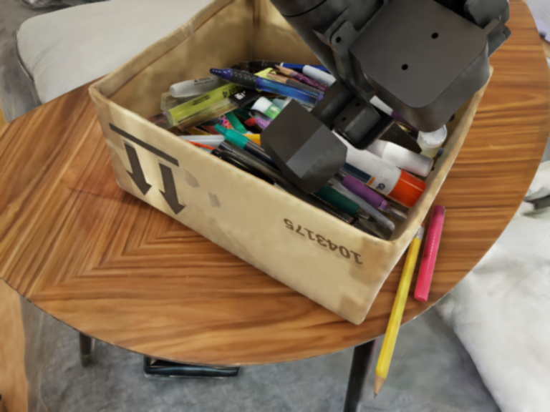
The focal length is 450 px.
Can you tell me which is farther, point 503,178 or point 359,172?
point 503,178

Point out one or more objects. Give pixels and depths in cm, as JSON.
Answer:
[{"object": "blue pen", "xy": [244, 77], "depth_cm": 39.2}, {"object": "pink stick", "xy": [425, 279], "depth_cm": 34.0}]

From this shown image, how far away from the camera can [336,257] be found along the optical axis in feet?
0.896

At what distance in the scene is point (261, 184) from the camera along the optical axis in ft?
0.863

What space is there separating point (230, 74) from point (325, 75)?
8.3 cm

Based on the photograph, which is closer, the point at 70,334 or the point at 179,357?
the point at 179,357

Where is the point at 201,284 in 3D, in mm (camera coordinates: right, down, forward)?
(-55, 59, 339)

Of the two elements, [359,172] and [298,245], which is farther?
[359,172]

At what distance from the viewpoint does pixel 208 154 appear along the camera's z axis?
27.5cm

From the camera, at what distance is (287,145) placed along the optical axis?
28.3cm

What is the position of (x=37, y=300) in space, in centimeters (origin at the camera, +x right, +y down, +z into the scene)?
(-17.1, 6.8, 32.4)

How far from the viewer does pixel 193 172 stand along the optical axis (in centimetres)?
29.6

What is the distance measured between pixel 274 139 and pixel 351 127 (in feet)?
0.164

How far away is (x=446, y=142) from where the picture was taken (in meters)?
0.410

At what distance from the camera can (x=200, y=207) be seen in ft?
1.063

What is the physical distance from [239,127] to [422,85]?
0.698ft

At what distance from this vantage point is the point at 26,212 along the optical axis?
0.369 metres

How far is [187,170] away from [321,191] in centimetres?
10.1
